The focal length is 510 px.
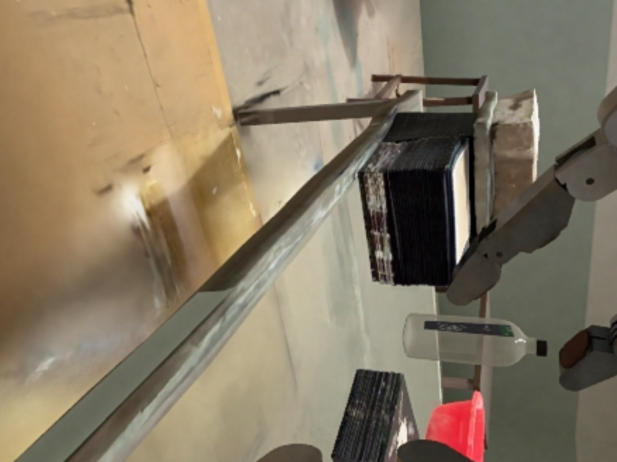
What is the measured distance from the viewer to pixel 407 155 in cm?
66.2

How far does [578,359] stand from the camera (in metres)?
0.38

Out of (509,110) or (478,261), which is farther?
(509,110)

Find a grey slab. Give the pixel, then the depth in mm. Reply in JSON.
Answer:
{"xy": [481, 151], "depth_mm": 668}

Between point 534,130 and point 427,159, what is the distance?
5.77 inches

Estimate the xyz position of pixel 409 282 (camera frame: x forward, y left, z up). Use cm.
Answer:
(69.2, -14.1, -7.1)

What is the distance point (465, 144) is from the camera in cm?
67.5

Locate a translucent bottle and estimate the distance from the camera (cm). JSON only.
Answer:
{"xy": [503, 340], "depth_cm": 83.0}

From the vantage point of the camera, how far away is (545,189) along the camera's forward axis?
332mm

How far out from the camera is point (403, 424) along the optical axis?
2.105 ft

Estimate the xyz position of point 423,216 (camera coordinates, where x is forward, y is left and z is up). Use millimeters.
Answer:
(635, -147, 19)

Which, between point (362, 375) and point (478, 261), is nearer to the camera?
point (478, 261)

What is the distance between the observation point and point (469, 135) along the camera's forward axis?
0.69m

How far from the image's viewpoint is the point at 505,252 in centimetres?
36.4

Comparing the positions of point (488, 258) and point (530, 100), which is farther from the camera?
point (530, 100)

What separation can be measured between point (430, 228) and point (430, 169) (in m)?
0.08

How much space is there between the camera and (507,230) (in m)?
0.35

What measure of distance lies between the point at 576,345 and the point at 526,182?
0.35 metres

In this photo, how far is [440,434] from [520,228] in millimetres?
884
